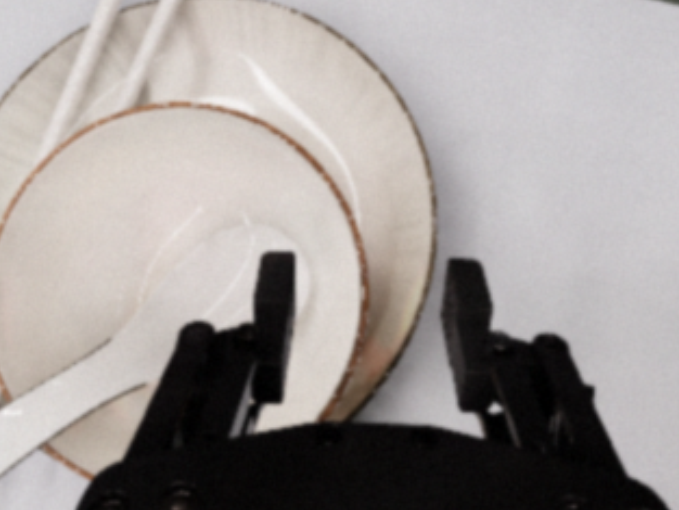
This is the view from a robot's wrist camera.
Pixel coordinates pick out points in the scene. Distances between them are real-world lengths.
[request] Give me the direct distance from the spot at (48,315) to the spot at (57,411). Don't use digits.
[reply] Four centimetres
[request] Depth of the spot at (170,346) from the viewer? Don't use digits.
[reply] Twenty-three centimetres
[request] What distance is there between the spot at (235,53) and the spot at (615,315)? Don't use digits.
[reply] Eighteen centimetres
